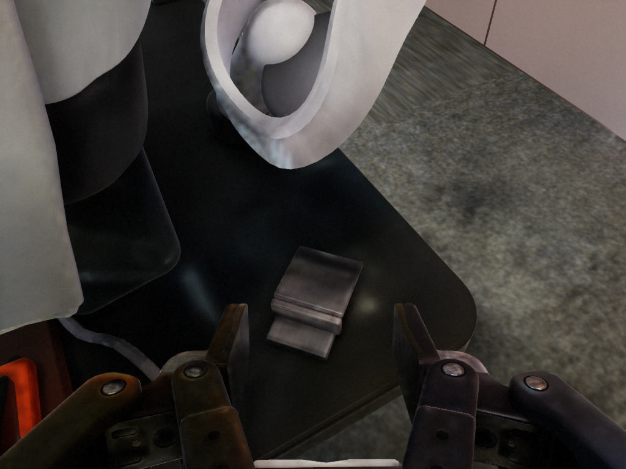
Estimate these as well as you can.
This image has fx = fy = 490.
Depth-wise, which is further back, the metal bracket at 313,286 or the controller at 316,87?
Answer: the metal bracket
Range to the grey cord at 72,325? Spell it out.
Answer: twenty-one centimetres
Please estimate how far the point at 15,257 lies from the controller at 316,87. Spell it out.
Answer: nine centimetres
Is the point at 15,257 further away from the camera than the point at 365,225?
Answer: no
